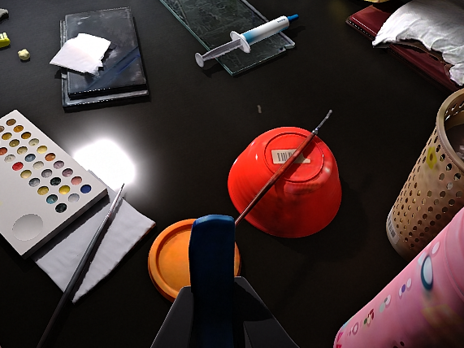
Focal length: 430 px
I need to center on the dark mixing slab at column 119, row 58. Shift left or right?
left

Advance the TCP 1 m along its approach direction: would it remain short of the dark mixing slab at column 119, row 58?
no

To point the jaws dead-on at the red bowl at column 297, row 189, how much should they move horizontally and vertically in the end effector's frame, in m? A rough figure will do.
right 0.08 m and down 0.11 m

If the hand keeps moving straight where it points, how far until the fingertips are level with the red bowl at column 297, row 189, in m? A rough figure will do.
around 0.24 m

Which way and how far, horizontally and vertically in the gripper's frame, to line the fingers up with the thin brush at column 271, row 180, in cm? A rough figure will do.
right 6 cm and down 10 cm

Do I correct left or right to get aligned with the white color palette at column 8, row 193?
left

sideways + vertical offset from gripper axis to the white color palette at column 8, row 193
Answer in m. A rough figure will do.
left 0.18 m and down 0.13 m

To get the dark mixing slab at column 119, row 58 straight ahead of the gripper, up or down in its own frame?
down

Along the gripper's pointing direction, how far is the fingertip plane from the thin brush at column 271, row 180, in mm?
around 236 mm

